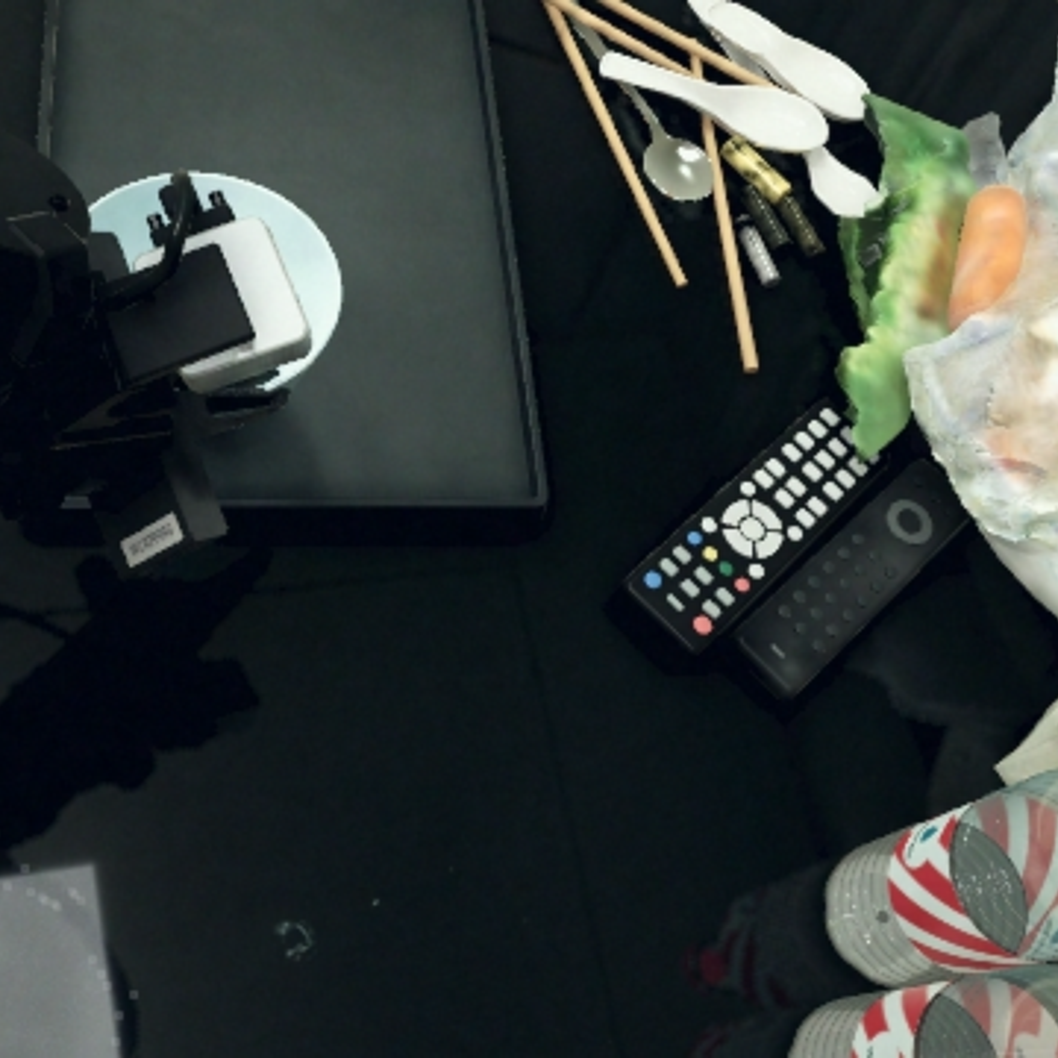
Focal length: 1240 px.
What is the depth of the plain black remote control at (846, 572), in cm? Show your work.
Real span: about 3.9 cm
Opposite edges: (823, 549), (881, 607)
Apparent span = sqrt((881 - 823)^2 + (607 - 549)^2) = 82 px
Depth = focal length * real span / apparent span = 1240 * 3.9 / 82 = 59.0 cm
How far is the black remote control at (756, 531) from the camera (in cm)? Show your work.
Real span: about 4.7 cm
Opposite edges: (719, 494), (788, 563)
Apparent span = sqrt((788 - 719)^2 + (563 - 494)^2) = 98 px
Depth = focal length * real span / apparent span = 1240 * 4.7 / 98 = 59.5 cm
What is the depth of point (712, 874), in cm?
53.7
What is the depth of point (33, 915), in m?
0.479
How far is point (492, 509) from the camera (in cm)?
57.3
